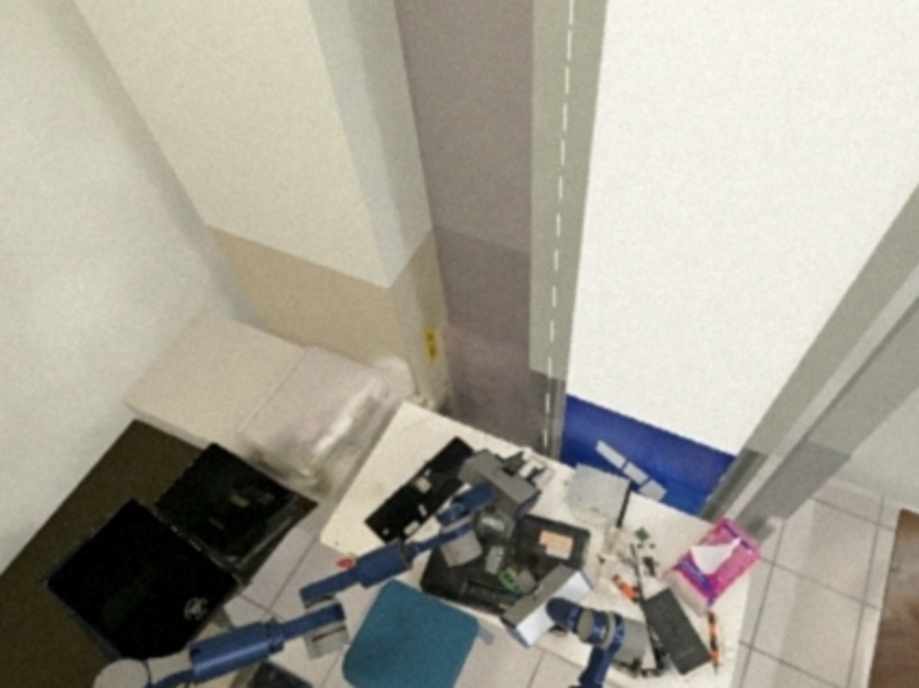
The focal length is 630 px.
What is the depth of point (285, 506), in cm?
154.8
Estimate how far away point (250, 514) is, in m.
1.538
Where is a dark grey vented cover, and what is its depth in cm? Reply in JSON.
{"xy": [694, 650], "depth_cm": 124.1}
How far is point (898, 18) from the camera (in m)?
0.541
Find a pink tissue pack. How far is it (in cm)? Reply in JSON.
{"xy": [722, 566], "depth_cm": 124.6}
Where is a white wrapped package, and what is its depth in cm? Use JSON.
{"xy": [338, 388], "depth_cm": 171.3}
